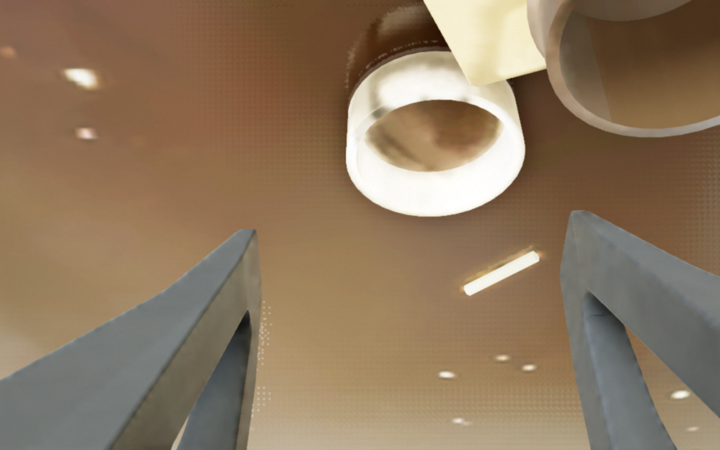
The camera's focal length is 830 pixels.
- Work out how far point (709,349) is from the white cap @ (455,137).
- roughly 0.095 metres
- Work out how far point (628,353) is from point (110,387).
- roughly 0.081 metres
- Work out how far point (643,43) is from point (577,290).
- roughly 0.040 metres
- Work out how far point (201,318) is from point (474,135).
- roughly 0.094 metres
